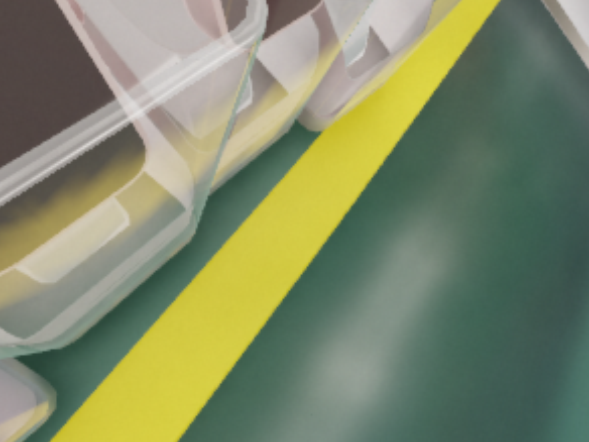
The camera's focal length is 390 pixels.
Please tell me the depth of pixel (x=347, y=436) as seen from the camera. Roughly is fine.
It's 19 cm away.
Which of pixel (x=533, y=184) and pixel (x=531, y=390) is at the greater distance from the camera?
Pixel (x=533, y=184), I'd say.
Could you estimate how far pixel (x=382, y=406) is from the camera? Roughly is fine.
Somewhere near 20 cm.
